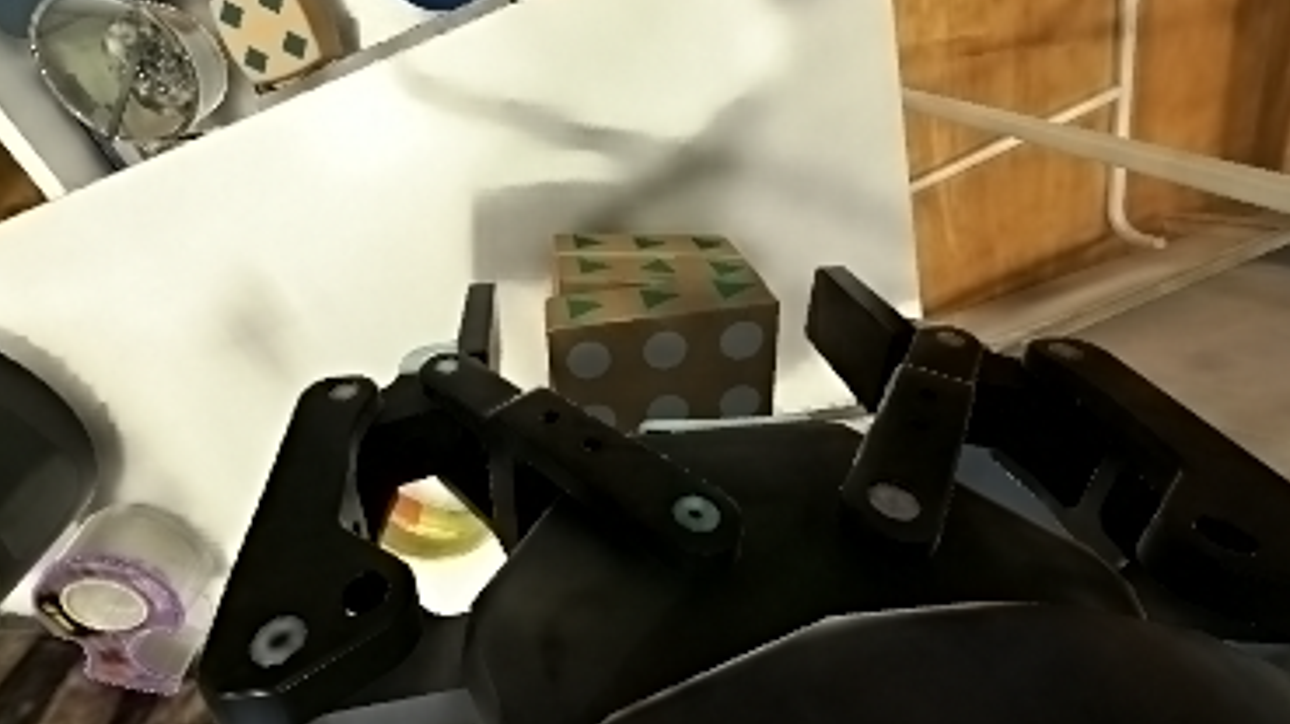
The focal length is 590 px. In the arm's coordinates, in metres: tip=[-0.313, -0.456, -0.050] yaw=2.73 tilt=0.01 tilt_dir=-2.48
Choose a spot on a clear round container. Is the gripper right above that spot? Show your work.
Clear round container: at (85, 71)
Spot straight below the gripper: (644, 280)
Offset right in the picture ~ -0.293 m
Offset up in the picture ~ 0.046 m
Picture right, in the arm's axes = (cos(yaw), sin(yaw)) = (cos(2.73), sin(2.73)) = (-0.916, 0.400)
Picture up, in the arm's axes = (-sin(yaw), cos(yaw)) = (-0.400, -0.916)
Move = offset right * picture right + offset up * picture up = -0.293 * (-0.916, 0.400) + 0.046 * (-0.400, -0.916) = (0.250, -0.159) m
Target = tip + move = (-0.313, -0.456) + (0.250, -0.159) = (-0.063, -0.615) m
Distance to move = sqrt(0.250**2 + (-0.159)**2) = 0.296 m
Lined up (within 0.02 m)? 0.296 >= 0.02, so no
